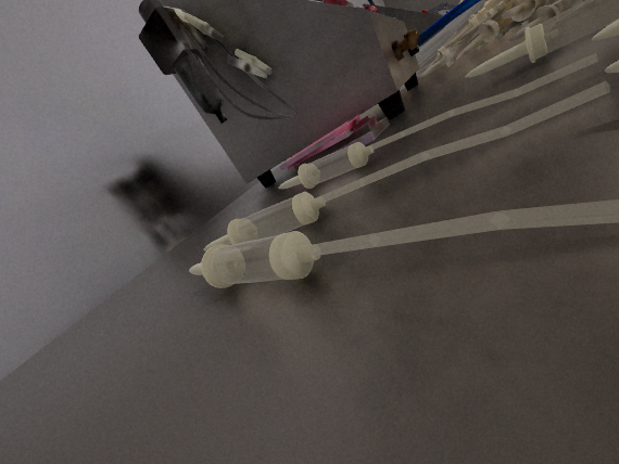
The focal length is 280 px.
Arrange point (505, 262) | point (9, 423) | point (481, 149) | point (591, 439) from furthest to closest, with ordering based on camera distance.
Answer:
1. point (9, 423)
2. point (481, 149)
3. point (505, 262)
4. point (591, 439)

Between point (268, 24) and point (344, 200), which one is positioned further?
point (268, 24)

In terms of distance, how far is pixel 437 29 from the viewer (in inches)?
11.12

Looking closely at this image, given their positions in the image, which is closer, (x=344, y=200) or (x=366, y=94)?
(x=344, y=200)

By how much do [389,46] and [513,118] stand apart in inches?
9.01

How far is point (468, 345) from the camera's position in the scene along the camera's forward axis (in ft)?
0.13

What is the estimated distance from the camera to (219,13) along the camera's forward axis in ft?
0.93

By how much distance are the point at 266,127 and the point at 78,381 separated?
287 mm

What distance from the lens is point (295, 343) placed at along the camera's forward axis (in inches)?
2.32

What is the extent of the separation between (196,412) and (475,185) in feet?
0.28

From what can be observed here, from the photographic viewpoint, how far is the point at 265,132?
1.090 feet

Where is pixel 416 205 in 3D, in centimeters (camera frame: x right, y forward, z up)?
(3.2, 8.6, 0.8)

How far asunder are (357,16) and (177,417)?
29.8 cm

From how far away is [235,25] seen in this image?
28.4 centimetres

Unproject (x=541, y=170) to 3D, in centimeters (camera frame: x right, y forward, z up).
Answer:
(5.2, 6.7, 1.4)

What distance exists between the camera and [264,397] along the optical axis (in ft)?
0.16

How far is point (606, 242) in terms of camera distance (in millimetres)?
42
